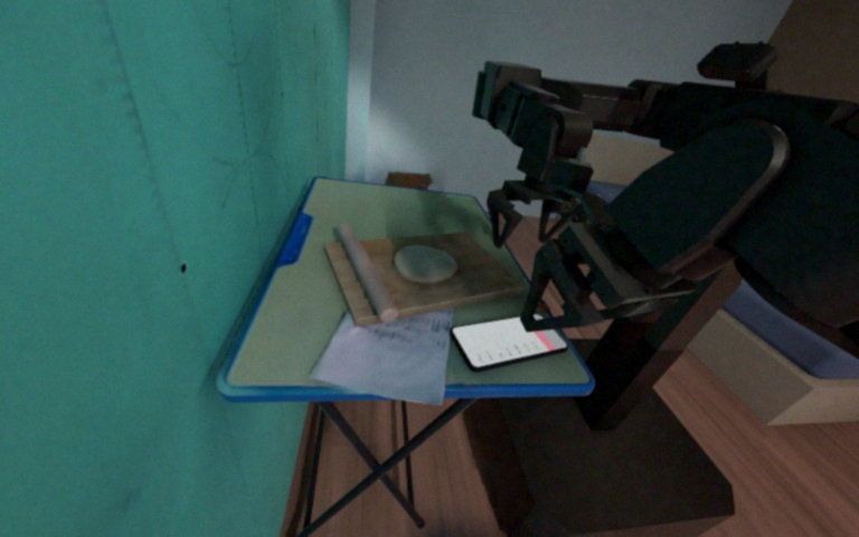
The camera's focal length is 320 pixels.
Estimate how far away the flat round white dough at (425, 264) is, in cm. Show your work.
Real size ≈ 10.9 cm
Endpoints: (393, 261), (457, 268)
Apparent size = sqrt((457 - 393)^2 + (268 - 261)^2) = 64 px
Depth = focal length * real size / apparent size = 320 * 10.9 / 64 = 54.5 cm
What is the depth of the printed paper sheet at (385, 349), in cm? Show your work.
Real size ≈ 14.9 cm
Endpoints: (329, 343), (447, 356)
Apparent size = sqrt((447 - 329)^2 + (356 - 343)^2) = 119 px
Depth = focal length * real size / apparent size = 320 * 14.9 / 119 = 40.1 cm
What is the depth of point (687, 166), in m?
0.176
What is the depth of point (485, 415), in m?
1.061
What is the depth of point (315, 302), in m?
0.458
